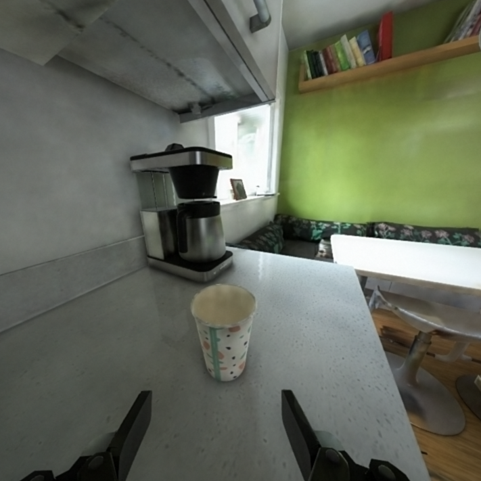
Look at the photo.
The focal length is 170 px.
<question>Which is the shorter reach from the fingertips, the white speckled paper cup or the coffee filter basket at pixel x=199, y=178?</question>
<answer>the white speckled paper cup</answer>
<question>Which is the shorter reach from the fingertips, the spot at pixel x=174, y=471 or the spot at pixel x=208, y=279?</question>
<answer>the spot at pixel x=174, y=471</answer>
<question>alignment move for the steel coffee carafe near x=203, y=242? In inches, please.</question>
<answer>left 2.5 in and up 5.4 in</answer>
<question>The spot at pixel x=303, y=289: lateral and vertical shift needed to align the TCP? In inches, please.</question>
<answer>right 8.0 in and up 0.5 in</answer>
